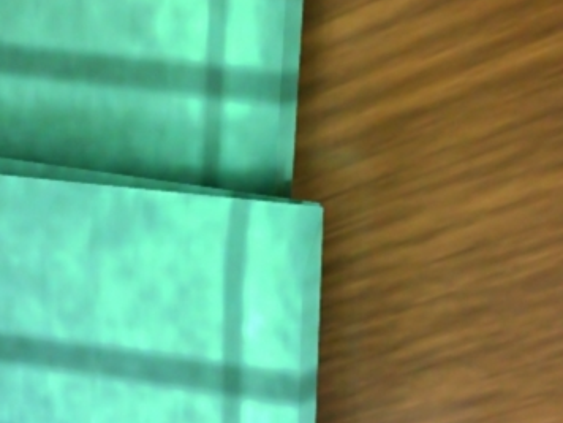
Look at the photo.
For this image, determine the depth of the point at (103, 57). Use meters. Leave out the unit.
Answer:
0.115
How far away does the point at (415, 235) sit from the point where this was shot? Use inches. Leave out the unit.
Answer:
4.6
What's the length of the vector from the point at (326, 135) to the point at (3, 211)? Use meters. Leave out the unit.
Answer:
0.033
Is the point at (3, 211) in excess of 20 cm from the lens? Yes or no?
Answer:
No.
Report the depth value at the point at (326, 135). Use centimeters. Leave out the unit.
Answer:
11.6
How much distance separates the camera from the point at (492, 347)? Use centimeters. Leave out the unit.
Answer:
11.8
